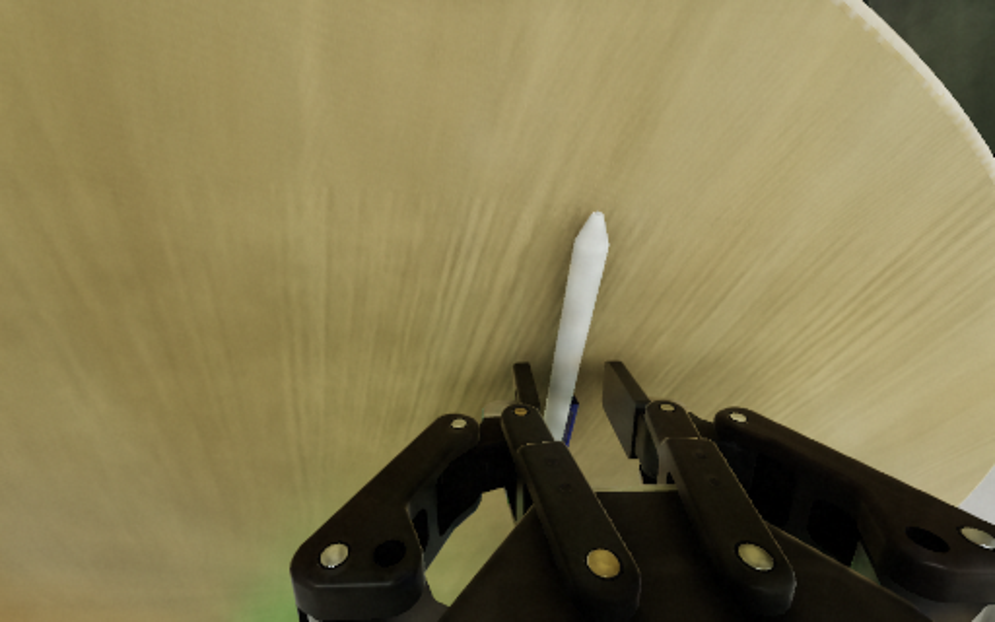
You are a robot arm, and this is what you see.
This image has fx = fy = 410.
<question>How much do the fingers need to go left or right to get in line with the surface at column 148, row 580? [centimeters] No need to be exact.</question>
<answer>From here, 31 centimeters to the left.</answer>
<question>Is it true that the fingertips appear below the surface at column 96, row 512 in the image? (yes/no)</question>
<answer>No.</answer>
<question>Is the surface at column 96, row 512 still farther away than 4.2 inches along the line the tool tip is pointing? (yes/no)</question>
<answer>No</answer>
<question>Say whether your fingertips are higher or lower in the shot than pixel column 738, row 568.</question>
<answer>In the shot, the fingertips appear higher than pixel column 738, row 568.</answer>
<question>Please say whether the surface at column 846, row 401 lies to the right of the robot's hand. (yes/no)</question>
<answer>Yes</answer>
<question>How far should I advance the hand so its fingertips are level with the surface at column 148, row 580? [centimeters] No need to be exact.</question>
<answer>Roughly 11 centimeters.</answer>
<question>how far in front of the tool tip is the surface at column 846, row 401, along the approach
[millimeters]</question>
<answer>Looks like 14 millimeters.</answer>
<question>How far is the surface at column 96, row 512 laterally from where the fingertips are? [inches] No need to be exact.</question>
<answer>It's 11 inches to the left.</answer>
